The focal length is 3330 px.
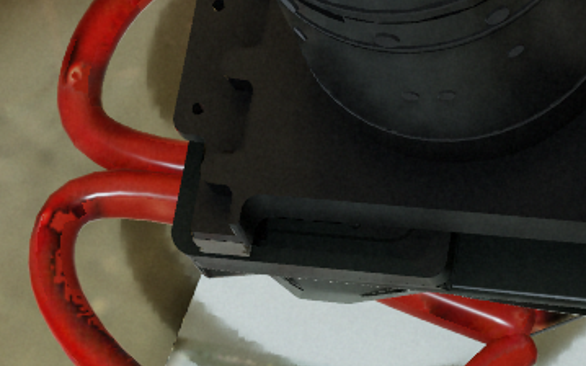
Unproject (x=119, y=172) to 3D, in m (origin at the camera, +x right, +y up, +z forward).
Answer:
(-0.035, 0.002, 0.676)

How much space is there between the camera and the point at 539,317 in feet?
2.172

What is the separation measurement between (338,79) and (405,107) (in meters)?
0.012

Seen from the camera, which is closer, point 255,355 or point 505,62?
point 505,62

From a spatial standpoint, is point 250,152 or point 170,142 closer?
point 250,152

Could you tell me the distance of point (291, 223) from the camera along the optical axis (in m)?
0.585

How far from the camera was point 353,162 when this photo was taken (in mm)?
569

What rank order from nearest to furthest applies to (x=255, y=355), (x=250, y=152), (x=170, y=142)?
(x=250, y=152)
(x=170, y=142)
(x=255, y=355)

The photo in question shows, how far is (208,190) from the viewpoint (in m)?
0.579

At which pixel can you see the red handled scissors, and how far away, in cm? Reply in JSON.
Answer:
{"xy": [61, 303], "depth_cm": 66.6}

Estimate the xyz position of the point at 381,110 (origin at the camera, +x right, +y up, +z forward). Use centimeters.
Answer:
(1.5, 1.2, 55.0)

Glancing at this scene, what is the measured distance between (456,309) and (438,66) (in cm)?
13.9

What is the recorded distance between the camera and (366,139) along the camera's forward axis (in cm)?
57.0

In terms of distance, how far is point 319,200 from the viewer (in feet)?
1.864

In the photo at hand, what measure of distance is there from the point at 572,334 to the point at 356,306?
4.7cm

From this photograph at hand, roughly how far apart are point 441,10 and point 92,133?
0.180 meters

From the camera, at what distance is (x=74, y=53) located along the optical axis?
68.6cm

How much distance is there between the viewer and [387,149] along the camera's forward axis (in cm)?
56.8
